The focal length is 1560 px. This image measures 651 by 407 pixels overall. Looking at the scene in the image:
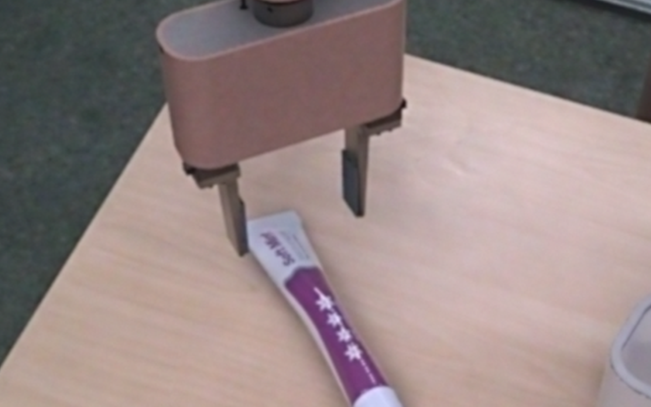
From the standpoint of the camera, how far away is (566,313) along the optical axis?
3.422ft

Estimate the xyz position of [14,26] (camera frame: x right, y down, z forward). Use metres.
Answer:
(-0.406, -0.231, 2.065)

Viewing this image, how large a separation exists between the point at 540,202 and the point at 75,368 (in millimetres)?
346

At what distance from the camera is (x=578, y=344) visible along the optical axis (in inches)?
40.42

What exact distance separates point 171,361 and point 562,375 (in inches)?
10.03

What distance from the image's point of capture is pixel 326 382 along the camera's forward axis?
1003mm

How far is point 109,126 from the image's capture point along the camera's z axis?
1952 millimetres

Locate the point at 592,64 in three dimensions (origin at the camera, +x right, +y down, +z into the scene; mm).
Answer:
(349, -182, 2042)

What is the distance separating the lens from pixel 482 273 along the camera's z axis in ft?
3.490

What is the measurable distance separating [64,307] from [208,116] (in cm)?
21.6

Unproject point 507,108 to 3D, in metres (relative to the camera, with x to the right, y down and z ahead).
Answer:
(0.136, -0.071, 1.166)

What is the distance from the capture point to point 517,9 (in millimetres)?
2108

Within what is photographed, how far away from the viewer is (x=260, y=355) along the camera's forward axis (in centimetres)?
101.6

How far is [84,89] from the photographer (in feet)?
6.537

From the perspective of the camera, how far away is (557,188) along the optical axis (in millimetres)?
1115
